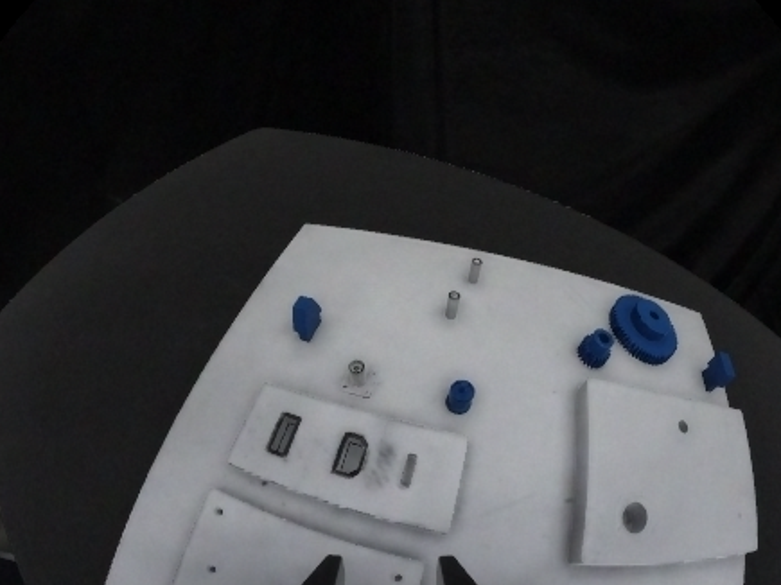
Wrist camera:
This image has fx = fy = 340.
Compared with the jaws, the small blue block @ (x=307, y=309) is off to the left.
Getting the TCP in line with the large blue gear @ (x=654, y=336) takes 19 cm to the right and 4 cm up.
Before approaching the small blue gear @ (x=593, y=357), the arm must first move 13 cm to the right and 3 cm up.
